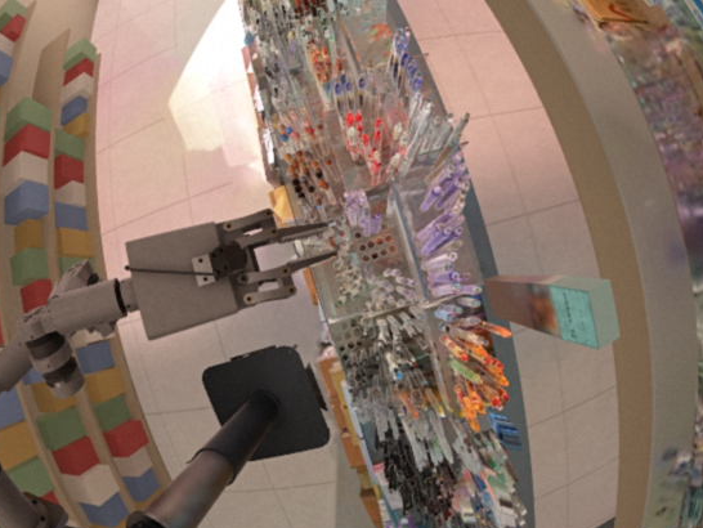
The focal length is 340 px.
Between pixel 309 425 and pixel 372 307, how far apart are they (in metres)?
1.175

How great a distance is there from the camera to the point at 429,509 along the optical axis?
56.3cm

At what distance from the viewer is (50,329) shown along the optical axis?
0.238 metres

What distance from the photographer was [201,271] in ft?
0.983

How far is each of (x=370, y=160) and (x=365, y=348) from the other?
0.355 metres

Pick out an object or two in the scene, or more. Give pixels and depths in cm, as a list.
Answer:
- long rectangular box [589, 325]: 31.7 cm

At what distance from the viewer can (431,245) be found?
39.9 centimetres

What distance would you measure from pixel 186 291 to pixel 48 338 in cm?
16.6

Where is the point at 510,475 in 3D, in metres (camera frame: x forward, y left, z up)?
(0.393, -0.228, -0.308)

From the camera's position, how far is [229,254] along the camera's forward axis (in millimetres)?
286

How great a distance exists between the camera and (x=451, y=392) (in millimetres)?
446

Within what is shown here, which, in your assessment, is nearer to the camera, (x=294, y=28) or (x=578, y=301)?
(x=578, y=301)

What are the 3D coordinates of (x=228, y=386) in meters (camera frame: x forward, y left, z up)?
(1.495, 0.588, -0.589)

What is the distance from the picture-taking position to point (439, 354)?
0.448 meters

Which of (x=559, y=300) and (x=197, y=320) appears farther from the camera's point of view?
(x=559, y=300)

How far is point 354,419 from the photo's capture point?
980 mm

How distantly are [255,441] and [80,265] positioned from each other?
94.5 centimetres

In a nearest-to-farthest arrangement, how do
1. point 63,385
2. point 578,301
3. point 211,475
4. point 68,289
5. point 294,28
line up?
point 63,385
point 578,301
point 68,289
point 294,28
point 211,475
